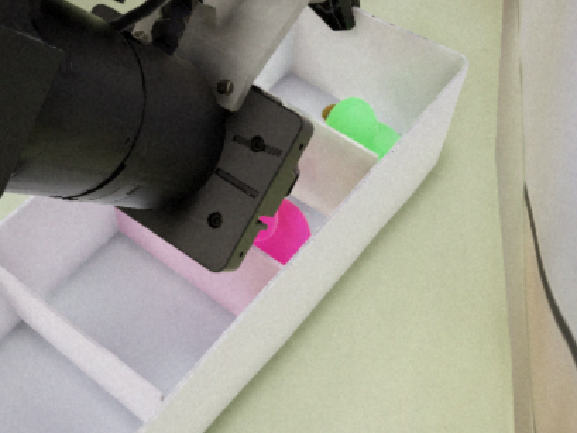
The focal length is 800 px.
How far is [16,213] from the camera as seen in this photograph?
13.42 inches

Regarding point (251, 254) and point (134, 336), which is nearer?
point (251, 254)

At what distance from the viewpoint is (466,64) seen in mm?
385

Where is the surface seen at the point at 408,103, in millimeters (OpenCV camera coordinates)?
(66, -62, 436)

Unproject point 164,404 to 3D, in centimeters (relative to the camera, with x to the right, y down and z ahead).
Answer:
(-4.5, 6.8, 28.9)

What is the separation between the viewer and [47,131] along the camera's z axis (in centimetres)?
19.7

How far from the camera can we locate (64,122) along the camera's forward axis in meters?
0.200

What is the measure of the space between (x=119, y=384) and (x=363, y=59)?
0.217 m

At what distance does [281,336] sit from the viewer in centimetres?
37.4

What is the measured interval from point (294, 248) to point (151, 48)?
16.2 cm

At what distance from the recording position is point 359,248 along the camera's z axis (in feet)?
1.327

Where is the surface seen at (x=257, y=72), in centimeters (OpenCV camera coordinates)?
(-1.1, -5.1, 28.1)

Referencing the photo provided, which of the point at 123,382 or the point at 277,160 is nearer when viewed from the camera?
the point at 277,160

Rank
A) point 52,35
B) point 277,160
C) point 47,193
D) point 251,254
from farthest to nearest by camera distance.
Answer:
1. point 251,254
2. point 277,160
3. point 47,193
4. point 52,35

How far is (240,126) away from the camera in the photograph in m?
0.282

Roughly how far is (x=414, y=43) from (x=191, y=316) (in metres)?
0.177

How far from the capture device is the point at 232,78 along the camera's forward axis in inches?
10.97

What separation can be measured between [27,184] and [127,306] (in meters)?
0.192

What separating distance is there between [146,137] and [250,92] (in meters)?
0.058

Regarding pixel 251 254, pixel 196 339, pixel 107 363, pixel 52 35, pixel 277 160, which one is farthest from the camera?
pixel 196 339

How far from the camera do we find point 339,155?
1.249ft

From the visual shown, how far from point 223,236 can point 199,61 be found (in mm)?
63

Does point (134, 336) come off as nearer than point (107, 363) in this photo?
No
